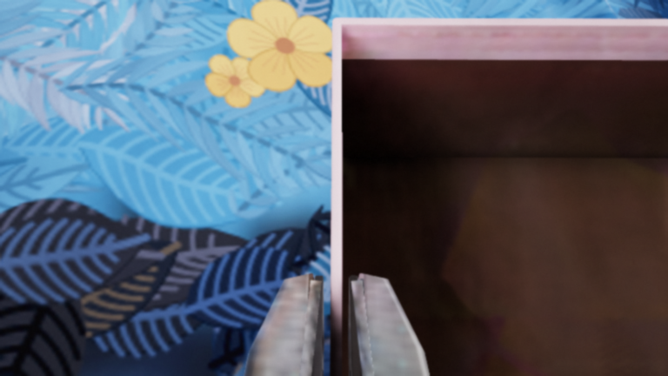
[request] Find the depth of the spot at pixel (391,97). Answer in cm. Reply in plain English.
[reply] In this image, the depth of the spot at pixel (391,97) is roughly 20 cm.
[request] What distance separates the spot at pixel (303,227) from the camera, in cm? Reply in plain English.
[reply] The camera sees the spot at pixel (303,227) at a depth of 26 cm.
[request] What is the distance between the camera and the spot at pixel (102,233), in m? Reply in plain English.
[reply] The camera sees the spot at pixel (102,233) at a depth of 0.22 m.
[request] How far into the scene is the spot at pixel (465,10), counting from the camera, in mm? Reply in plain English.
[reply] The spot at pixel (465,10) has a depth from the camera of 337 mm.
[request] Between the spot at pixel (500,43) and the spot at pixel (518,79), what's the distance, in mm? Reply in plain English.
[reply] Measured point to point, the spot at pixel (500,43) and the spot at pixel (518,79) are 18 mm apart.
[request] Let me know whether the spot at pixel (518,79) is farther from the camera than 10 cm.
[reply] yes
